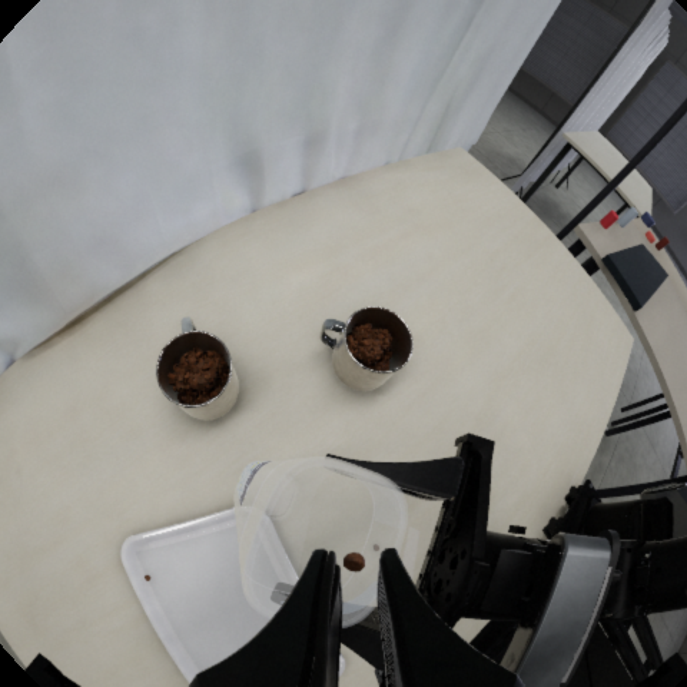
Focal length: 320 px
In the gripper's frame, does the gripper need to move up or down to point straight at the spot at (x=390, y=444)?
Move down.
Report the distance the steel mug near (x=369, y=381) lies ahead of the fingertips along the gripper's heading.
Roughly 27.6 cm.
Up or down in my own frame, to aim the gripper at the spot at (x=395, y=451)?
The gripper should go down.
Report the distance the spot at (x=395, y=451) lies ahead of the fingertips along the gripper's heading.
Roughly 28.4 cm.
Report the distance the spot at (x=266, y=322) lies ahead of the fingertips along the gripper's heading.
Roughly 32.7 cm.
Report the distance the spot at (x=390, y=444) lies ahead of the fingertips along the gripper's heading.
Roughly 28.7 cm.
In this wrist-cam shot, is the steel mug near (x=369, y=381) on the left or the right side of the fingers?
Right, as far as I can tell.
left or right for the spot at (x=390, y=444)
Confirmed: right.
